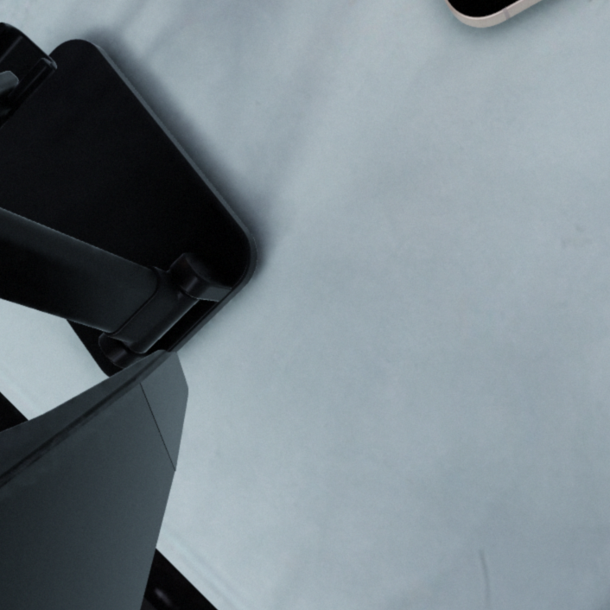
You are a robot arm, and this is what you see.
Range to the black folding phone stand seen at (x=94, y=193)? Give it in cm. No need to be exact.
The depth is 32 centimetres.
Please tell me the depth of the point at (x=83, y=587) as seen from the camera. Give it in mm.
Around 112 millimetres.
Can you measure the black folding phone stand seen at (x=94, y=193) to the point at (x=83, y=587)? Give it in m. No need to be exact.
Approximately 0.23 metres.
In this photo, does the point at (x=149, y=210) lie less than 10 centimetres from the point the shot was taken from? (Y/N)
N
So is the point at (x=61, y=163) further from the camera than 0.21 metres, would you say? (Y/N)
Y
